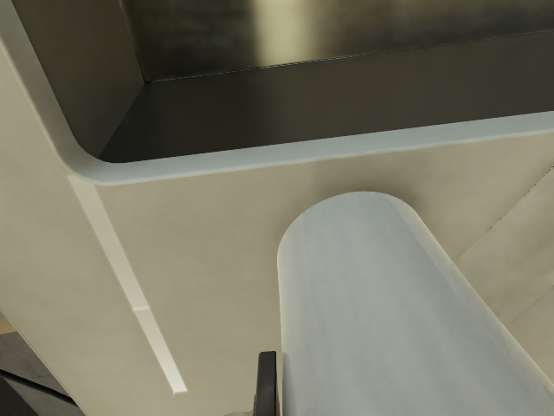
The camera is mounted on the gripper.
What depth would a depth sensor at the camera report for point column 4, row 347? Approximately 1659mm.
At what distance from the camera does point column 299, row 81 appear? Approximately 300mm.
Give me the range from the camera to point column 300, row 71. Approximately 319mm.
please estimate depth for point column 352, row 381 Approximately 104mm.
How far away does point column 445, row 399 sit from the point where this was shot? Approximately 91mm.
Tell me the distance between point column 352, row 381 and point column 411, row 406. Approximately 16mm.
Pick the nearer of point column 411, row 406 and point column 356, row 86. Point column 411, row 406.
